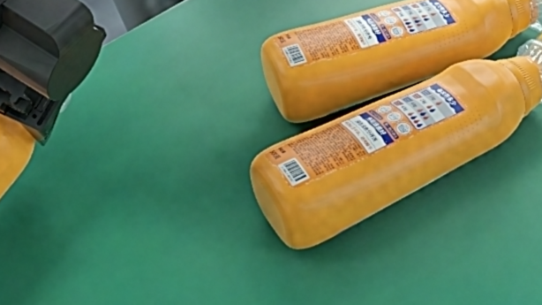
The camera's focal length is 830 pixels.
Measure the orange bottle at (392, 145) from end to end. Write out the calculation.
True size ≈ 27.3 cm
Opposite edges: (262, 211), (540, 72)
Size in the image = √((540 − 262)² + (211 − 72)²) = 311 px
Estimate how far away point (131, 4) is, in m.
1.12
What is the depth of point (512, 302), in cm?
62.8
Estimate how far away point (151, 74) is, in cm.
85.6
